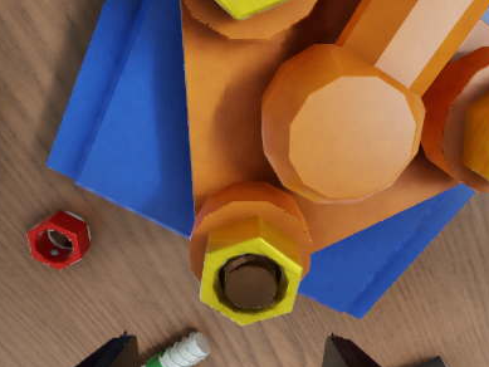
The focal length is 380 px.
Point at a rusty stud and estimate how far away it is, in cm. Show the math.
Pixel: (236, 278)
Edges: (219, 281), (279, 281)
Apparent size = 279 - 219 = 60 px
Physical size ≈ 1.9 cm
Depth = focal length · physical size / apparent size = 380 · 1.9 / 60 = 12.0 cm
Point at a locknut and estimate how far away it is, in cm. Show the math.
Pixel: (81, 239)
Edges: (48, 216), (71, 263)
Apparent size = √((71 - 48)² + (263 - 216)²) = 52 px
Physical size ≈ 3.2 cm
Depth = focal length · physical size / apparent size = 380 · 3.2 / 52 = 23.4 cm
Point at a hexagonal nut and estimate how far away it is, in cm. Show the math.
Pixel: (279, 246)
Edges: (243, 325), (261, 216)
Apparent size = √((261 - 243)² + (325 - 216)²) = 110 px
Physical size ≈ 3.6 cm
Depth = focal length · physical size / apparent size = 380 · 3.6 / 110 = 12.4 cm
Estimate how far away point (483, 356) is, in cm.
28.7
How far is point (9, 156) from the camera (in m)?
0.225
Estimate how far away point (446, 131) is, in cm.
11.3
